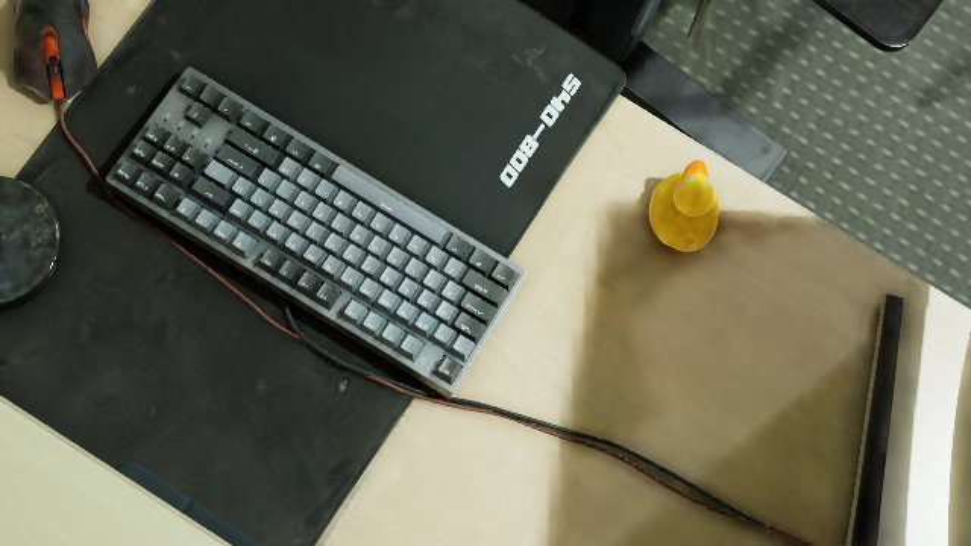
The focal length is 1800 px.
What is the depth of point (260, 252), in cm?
156.7
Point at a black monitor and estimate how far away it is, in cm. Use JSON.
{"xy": [879, 385], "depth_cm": 160.1}
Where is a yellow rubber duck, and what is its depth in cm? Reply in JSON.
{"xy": [685, 213], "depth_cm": 159.5}
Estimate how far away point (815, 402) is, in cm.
161.0
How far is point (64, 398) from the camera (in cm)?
154.0
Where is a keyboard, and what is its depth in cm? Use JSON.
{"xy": [231, 161], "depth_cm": 158.0}
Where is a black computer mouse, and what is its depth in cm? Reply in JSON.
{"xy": [56, 35], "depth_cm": 159.3}
